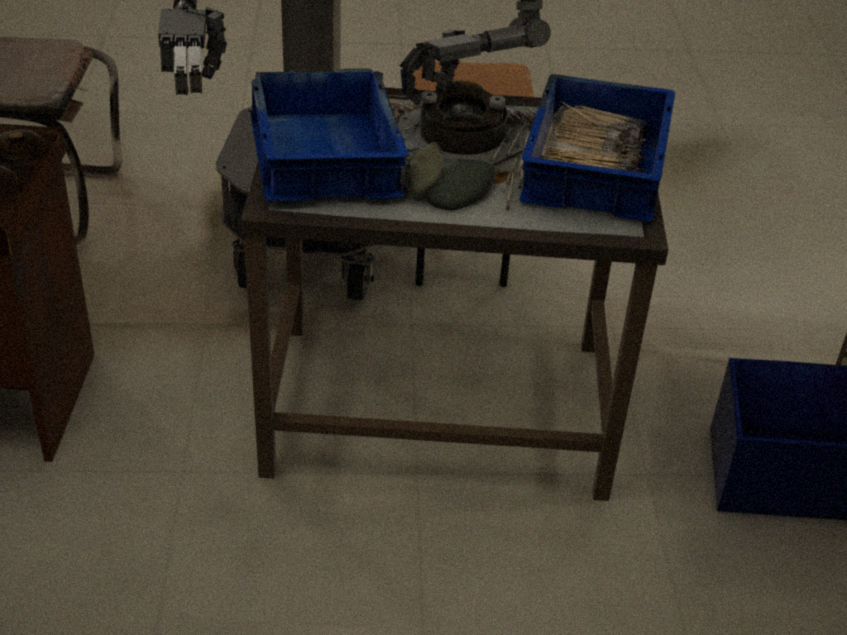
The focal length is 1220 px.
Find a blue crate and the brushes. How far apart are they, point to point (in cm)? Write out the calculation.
Blue crate: pixel (334, 148), depth ≈ 281.4 cm
Brushes: pixel (604, 150), depth ≈ 279.6 cm
Difference in the image plane ≈ 62.0 cm
Depth difference = 281.4 - 279.6 = 1.8 cm
Total distance = √(difference in the image plane² + depth difference²) = √(62.0² + 1.8²) = 62.0 cm
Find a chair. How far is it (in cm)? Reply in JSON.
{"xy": [29, 78], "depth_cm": 363.9}
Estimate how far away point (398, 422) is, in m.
3.002
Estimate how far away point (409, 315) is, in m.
3.642
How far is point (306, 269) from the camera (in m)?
3.793
